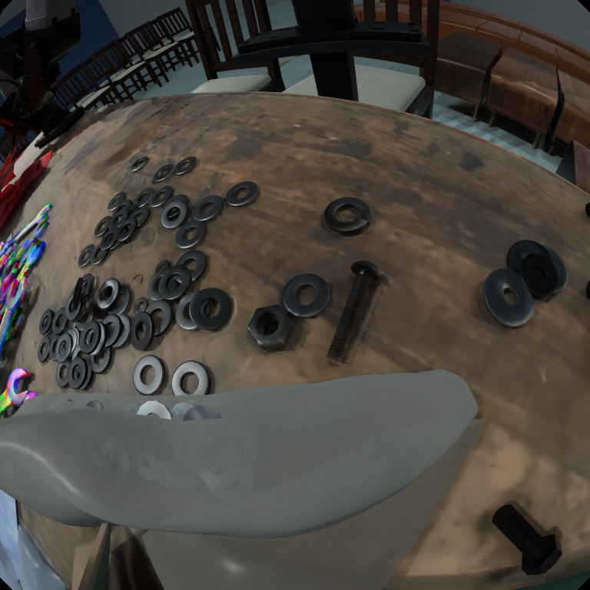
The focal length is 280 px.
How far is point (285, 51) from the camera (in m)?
0.216
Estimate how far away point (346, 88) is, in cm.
25.9
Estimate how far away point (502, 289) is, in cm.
7.8
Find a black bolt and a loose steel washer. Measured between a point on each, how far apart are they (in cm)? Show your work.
Black bolt: at (359, 293), depth ≈ 8.6 cm
Loose steel washer: at (165, 278), depth ≈ 11.1 cm
Offset across the image ≈ 7.5 cm
Depth offset = 11.1 − 8.6 = 2.5 cm
Straight-line distance = √(offset across the image² + depth offset²) = √(7.5² + 2.5²) = 7.9 cm
